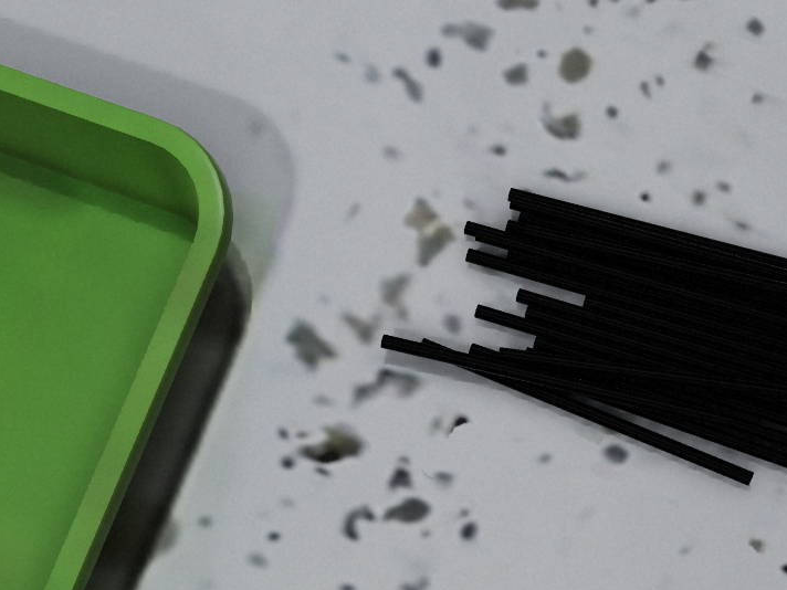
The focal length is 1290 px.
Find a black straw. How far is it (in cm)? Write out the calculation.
Pixel: (560, 380)
Edge pixels: (381, 341), (730, 421)
Span in pixels = sqrt((730 - 381)^2 + (421 - 341)^2) = 358 px
Real span ≈ 11.9 cm
Distance from the camera = focal length * real span / span in pixels = 1290 * 11.9 / 358 = 42.9 cm
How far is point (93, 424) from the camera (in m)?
0.444
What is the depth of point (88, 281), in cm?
45.3
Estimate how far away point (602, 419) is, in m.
0.425
